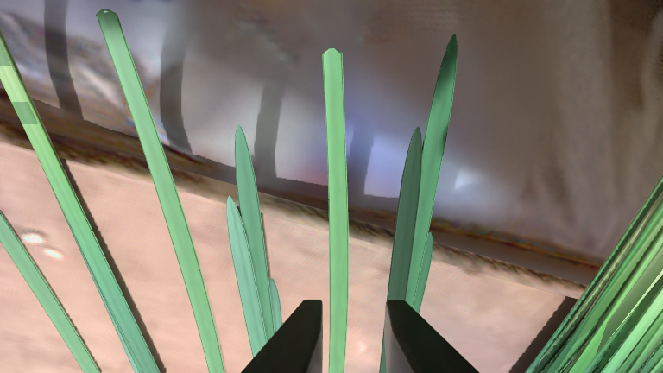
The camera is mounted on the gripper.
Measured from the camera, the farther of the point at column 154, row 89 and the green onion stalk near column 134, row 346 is the green onion stalk near column 134, row 346.
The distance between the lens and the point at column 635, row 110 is 27.6cm.
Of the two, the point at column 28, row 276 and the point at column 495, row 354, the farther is the point at column 495, row 354.
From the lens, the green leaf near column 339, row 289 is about 21.3cm away.
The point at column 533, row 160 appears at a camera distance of 22.7cm.
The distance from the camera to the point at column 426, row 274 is 20.7cm.
